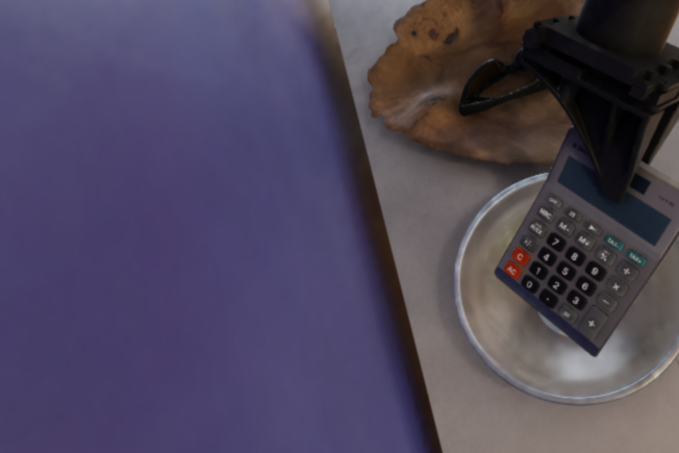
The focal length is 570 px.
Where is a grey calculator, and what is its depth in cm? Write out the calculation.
Location: (595, 262)
Opposite edges: (531, 208), (650, 278)
Apparent span = √((650 − 531)² + (278 − 208)²) = 138 px
Actual span ≈ 9.9 cm
Distance from the camera = focal length × actual span ÷ apparent span = 570 × 9.9 ÷ 138 = 40.9 cm
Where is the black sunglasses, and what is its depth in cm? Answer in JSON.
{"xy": [470, 91], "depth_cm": 63.3}
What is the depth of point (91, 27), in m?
0.31
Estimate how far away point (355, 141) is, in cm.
78.8
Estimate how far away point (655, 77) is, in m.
0.34
